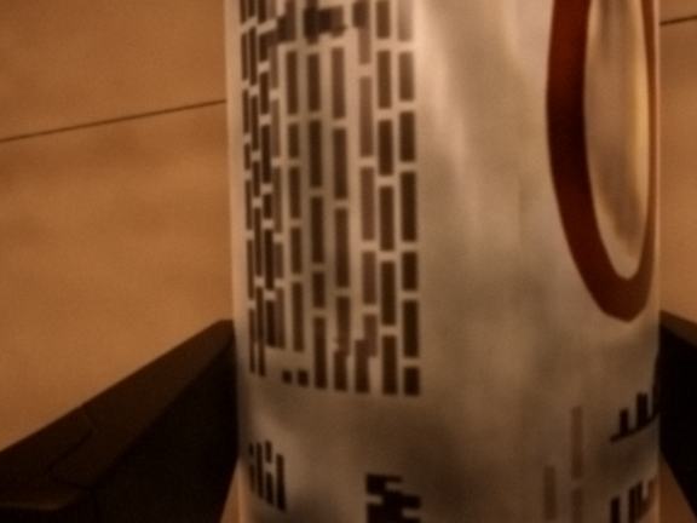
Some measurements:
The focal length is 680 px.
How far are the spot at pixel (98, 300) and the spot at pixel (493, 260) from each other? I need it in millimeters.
Around 125 mm.
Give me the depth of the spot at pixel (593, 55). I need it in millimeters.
Around 79 mm.
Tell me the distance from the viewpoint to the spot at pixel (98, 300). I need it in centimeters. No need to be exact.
Around 17 cm.
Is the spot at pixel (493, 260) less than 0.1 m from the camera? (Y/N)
Y.
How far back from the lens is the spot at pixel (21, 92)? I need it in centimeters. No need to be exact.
Around 18 cm.
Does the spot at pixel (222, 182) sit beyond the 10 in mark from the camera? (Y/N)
N.
